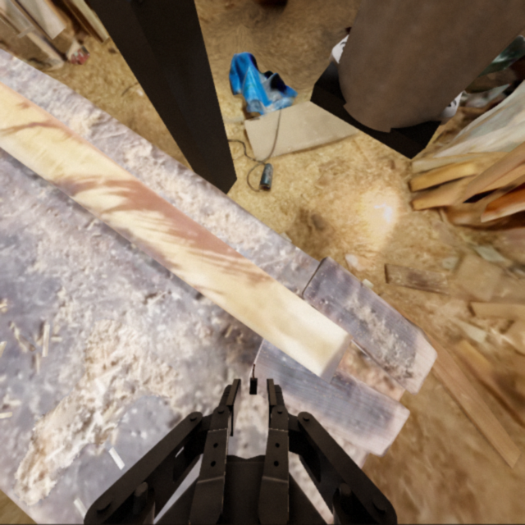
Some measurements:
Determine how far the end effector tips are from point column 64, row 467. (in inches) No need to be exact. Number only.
9
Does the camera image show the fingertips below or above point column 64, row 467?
above
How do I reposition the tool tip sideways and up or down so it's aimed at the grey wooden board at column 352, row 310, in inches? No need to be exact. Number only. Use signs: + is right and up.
[5, 3]
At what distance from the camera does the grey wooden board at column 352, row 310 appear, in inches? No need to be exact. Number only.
7
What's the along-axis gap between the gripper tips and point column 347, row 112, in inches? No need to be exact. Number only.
1
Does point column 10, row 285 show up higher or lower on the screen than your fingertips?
higher
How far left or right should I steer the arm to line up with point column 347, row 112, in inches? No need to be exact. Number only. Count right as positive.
5
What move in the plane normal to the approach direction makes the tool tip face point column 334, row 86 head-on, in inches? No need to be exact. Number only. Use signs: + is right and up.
[4, 15]
